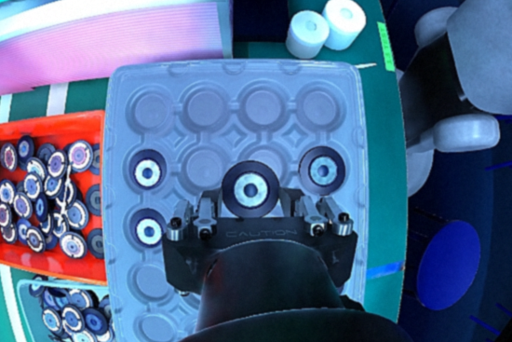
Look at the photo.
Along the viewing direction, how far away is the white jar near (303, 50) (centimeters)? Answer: 37.6
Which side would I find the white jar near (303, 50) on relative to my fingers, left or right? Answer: right
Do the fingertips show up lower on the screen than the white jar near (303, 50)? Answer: yes
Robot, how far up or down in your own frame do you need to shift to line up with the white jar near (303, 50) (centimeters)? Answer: up: 15.9
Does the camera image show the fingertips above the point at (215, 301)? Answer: yes
